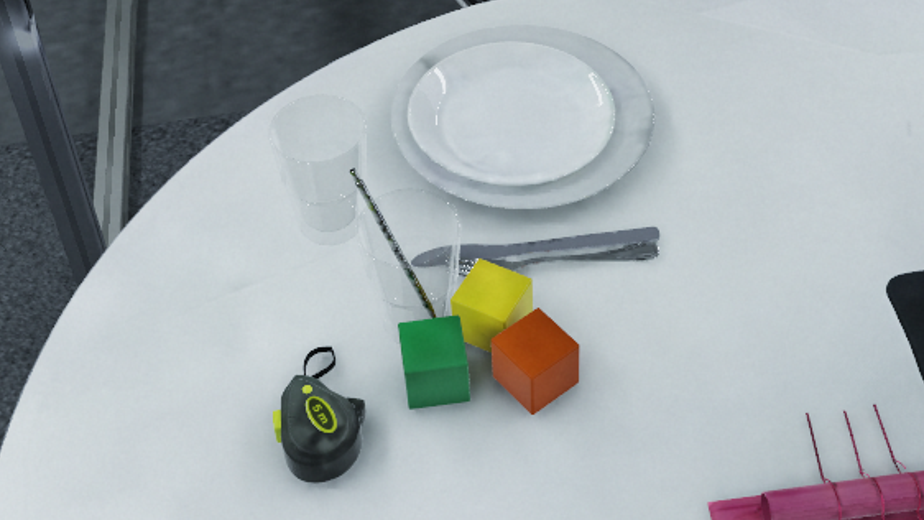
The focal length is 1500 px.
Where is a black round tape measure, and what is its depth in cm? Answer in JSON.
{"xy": [303, 420], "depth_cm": 112.9}
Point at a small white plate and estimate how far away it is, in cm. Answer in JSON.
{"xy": [502, 86], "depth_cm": 141.1}
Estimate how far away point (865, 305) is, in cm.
122.1
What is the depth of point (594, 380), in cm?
118.4
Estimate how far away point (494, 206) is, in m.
1.289
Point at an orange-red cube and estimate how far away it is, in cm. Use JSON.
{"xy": [546, 361], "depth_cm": 113.9}
